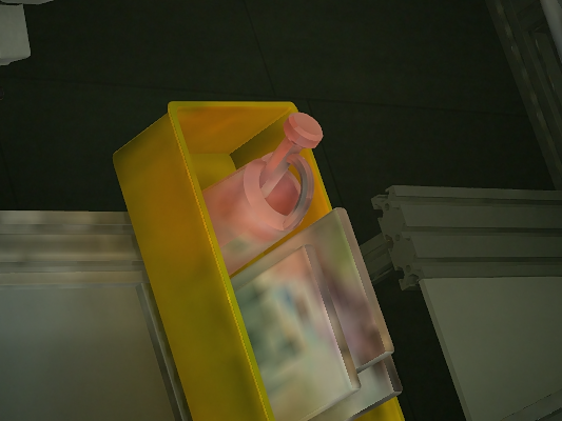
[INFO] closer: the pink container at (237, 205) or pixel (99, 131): the pink container at (237, 205)
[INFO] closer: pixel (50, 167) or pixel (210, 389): pixel (210, 389)
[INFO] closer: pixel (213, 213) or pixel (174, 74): pixel (213, 213)
